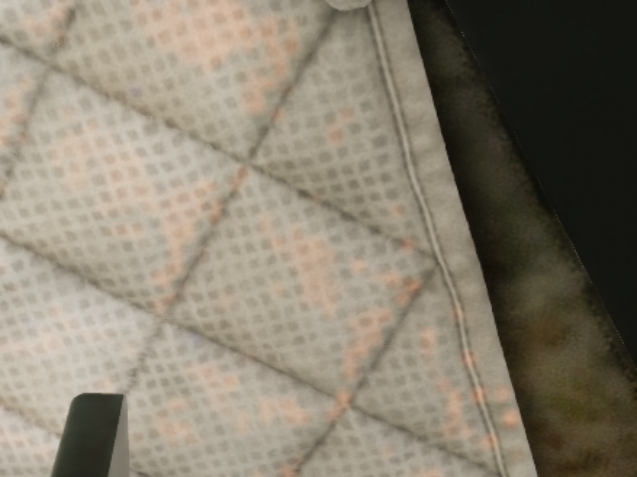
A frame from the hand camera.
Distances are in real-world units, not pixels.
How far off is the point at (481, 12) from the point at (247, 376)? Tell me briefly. About 110 millimetres, straight-line.
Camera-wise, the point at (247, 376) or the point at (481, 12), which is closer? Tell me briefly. The point at (481, 12) is closer.
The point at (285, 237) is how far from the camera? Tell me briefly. Maybe 303 millimetres.
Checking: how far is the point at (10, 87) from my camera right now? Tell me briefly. Depth: 290 millimetres.
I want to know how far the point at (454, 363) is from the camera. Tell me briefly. Somewhere near 319 millimetres.
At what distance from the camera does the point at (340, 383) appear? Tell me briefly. Maybe 324 millimetres.
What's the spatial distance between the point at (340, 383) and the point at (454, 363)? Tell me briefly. 29 millimetres
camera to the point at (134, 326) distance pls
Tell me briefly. About 320 millimetres.
